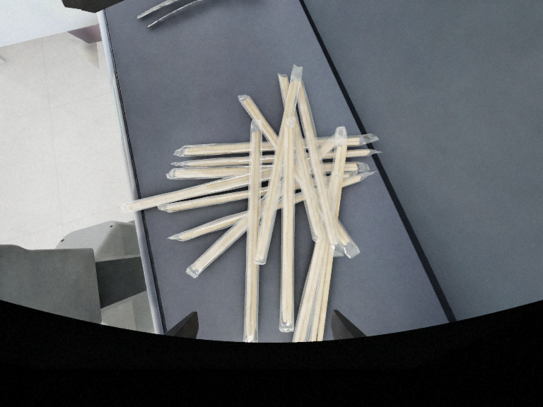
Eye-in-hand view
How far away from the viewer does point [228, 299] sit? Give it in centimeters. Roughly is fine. 21 centimeters
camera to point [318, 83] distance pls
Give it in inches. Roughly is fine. 11 inches
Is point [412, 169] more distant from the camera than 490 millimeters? no
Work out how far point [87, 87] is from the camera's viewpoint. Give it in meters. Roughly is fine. 1.25 meters
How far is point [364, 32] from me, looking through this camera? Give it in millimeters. 208 millimeters
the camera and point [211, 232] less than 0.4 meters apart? yes
